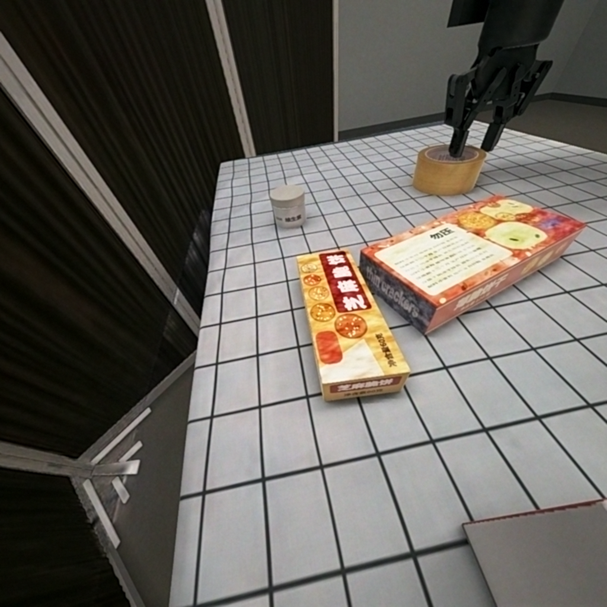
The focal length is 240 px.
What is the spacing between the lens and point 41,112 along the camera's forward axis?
1.481ft

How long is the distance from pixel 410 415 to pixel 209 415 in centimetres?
15.5

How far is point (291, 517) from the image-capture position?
143mm

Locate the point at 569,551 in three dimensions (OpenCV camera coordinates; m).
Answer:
(0.080, 0.075, 0.071)

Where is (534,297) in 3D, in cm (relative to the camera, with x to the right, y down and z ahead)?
(22.8, -0.6, 23.3)

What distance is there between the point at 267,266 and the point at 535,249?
0.278m

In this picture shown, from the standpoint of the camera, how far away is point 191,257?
859 millimetres

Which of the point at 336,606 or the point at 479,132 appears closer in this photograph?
the point at 336,606

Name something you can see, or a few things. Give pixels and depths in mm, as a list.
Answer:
- yellow tape roll [451, 180]: 367 mm
- yellow snack box [345, 313]: 201 mm
- white small jar [282, 218]: 357 mm
- orange snack box [476, 249]: 225 mm

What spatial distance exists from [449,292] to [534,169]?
43.2cm

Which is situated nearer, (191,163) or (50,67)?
(50,67)

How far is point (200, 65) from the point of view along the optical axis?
723mm

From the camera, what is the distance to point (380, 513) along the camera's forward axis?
14.0cm

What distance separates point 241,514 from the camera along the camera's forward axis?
0.146 metres

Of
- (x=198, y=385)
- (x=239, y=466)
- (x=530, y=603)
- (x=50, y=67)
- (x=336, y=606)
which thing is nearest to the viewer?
(x=530, y=603)

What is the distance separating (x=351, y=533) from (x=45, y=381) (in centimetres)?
86.3

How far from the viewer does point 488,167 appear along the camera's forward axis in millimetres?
442

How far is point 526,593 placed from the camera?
91 millimetres
